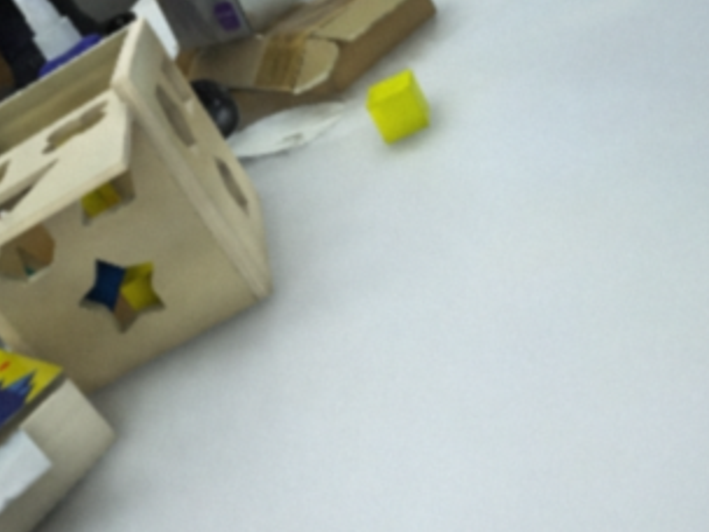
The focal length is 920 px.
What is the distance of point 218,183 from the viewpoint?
1.648 feet

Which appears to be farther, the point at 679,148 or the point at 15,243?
the point at 15,243

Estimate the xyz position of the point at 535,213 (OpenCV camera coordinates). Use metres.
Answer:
(0.084, -0.025, 0.435)

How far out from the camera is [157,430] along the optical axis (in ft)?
1.456

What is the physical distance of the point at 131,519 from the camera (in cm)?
39.6

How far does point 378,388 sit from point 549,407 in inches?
3.16

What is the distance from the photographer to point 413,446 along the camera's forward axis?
1.141 feet

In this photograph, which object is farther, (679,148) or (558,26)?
(558,26)

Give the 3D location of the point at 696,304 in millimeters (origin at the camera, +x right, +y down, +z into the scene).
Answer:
(121, 13, 337)

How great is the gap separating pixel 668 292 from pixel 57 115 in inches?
15.15

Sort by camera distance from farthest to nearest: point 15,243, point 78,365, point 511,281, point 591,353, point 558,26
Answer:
point 558,26
point 15,243
point 78,365
point 511,281
point 591,353

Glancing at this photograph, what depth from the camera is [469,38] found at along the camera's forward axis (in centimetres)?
65.9

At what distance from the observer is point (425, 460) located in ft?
1.112

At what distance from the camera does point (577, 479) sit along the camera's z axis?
0.300 meters

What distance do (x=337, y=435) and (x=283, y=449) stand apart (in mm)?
26

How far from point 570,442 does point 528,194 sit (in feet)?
0.547

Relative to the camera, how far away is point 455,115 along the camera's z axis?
22.28 inches
